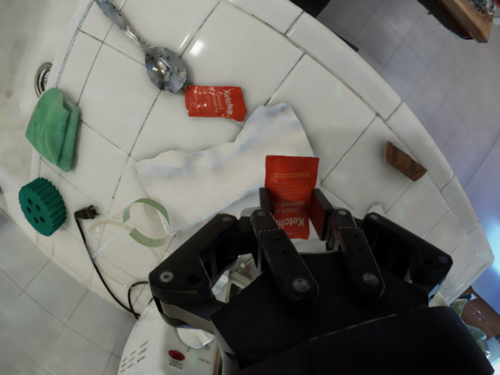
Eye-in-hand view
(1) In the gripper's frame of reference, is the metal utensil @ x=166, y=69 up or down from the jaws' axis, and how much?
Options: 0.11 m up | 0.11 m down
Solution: 0.11 m up
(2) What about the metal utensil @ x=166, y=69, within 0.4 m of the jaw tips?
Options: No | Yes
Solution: Yes
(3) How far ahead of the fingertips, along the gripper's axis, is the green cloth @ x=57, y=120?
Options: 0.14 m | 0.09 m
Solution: 0.09 m
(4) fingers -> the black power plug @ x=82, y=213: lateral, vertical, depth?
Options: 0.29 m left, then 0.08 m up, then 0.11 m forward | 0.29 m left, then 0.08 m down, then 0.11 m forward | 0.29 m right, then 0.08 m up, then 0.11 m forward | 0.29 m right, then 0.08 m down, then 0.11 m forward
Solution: 0.29 m left, then 0.08 m down, then 0.11 m forward
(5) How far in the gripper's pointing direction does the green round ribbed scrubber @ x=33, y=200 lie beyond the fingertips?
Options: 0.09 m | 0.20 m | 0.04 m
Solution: 0.09 m
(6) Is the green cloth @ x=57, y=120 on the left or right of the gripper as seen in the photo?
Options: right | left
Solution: left
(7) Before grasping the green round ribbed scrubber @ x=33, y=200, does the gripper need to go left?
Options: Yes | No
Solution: Yes
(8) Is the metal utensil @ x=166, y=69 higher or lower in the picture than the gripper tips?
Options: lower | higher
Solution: higher
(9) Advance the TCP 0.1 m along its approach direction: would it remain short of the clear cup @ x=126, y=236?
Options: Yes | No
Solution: No
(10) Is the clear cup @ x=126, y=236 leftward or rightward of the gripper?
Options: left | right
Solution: left
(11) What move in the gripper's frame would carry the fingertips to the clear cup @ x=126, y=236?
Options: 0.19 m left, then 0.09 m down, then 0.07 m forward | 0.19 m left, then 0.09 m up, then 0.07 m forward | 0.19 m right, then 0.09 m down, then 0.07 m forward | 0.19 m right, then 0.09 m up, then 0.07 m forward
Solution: 0.19 m left, then 0.09 m down, then 0.07 m forward
